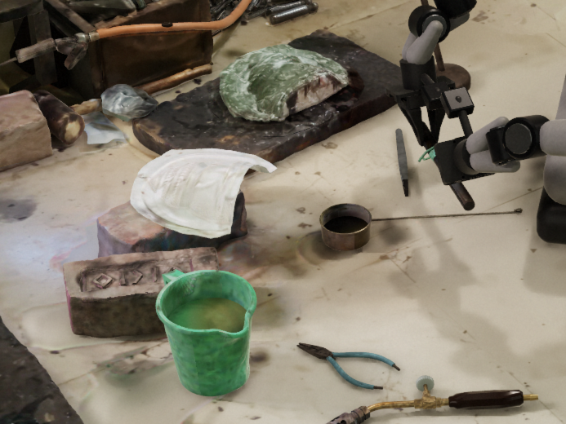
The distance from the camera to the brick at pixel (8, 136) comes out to 3.84 m.
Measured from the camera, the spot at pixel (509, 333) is 3.44 m away.
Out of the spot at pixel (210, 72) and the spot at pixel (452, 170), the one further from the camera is the spot at pixel (210, 72).
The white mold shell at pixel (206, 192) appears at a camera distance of 3.58 m.
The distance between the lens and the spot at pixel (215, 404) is 3.35 m.
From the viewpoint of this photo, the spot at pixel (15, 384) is 3.34 m away.
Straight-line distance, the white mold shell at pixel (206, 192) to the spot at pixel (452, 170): 0.40 m.
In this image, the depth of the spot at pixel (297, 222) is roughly 3.70 m.
